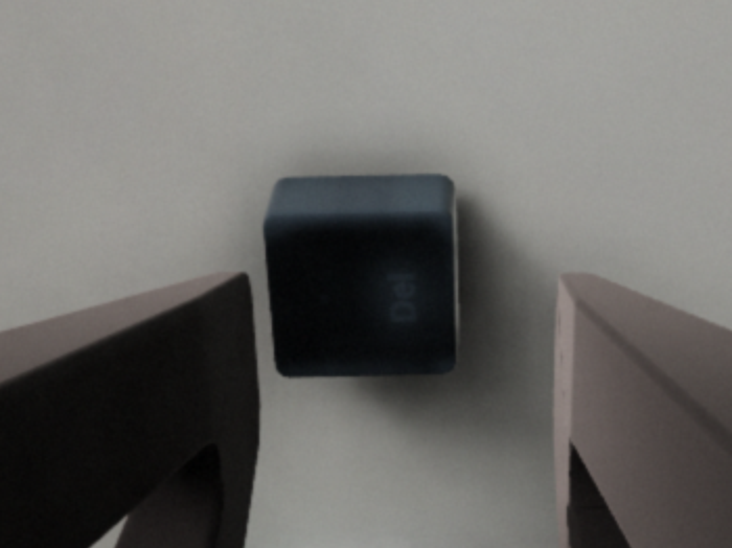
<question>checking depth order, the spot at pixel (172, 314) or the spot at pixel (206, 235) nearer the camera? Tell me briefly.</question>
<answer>Pretty sure it's the spot at pixel (172, 314).</answer>
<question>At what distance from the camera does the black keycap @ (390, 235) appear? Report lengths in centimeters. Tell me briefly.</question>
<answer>The black keycap @ (390, 235) sits about 10.6 cm away.</answer>
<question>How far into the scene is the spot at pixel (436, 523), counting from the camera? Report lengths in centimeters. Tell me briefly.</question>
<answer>About 13.0 cm from the camera.</answer>
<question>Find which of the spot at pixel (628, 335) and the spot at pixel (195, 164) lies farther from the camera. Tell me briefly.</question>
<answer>The spot at pixel (195, 164) is farther.</answer>
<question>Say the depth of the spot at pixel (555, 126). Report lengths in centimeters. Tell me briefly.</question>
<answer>The spot at pixel (555, 126) sits about 11.0 cm away.</answer>
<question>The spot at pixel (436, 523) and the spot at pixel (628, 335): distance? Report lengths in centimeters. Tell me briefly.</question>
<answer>I'd say 7.0 cm.</answer>
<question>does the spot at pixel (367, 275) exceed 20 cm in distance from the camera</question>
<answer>no</answer>
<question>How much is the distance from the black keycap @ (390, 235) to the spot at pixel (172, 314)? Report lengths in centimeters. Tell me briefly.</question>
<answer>My estimate is 3.4 cm.</answer>
